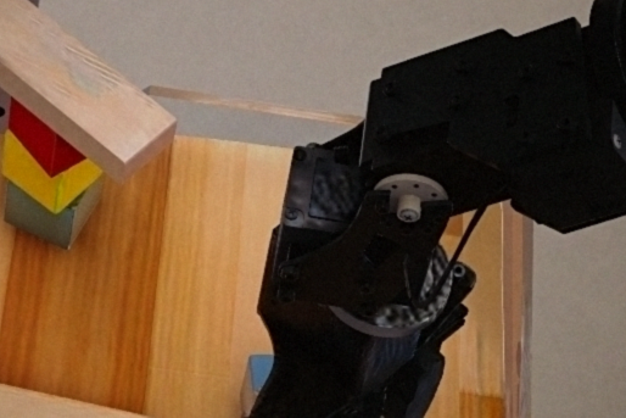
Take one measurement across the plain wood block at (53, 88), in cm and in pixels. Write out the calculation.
Actual size ~ 3.2 cm
Edges: (33, 114), (87, 47)
Apparent size = sqrt((87 - 33)**2 + (114 - 47)**2) = 86 px
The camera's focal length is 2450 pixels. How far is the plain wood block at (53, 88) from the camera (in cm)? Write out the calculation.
Depth = focal length * actual size / apparent size = 2450 * 3.2 / 86 = 91.2 cm
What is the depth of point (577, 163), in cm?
63.9
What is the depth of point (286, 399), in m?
0.77
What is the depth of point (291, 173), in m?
0.73
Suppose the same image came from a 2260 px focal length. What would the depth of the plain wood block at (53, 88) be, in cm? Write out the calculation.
Depth = focal length * actual size / apparent size = 2260 * 3.2 / 86 = 84.1 cm
